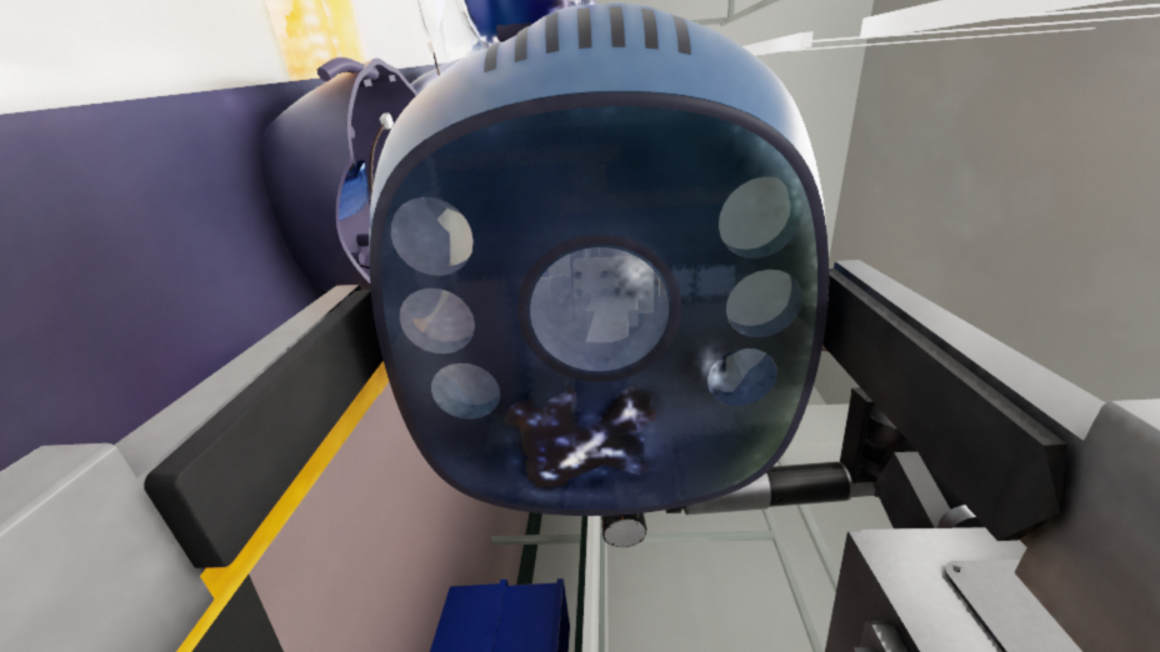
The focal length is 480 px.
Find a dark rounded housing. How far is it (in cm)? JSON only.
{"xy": [675, 187], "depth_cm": 6.3}
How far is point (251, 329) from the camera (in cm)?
17.0
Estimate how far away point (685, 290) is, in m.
0.069
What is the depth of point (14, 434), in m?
0.102
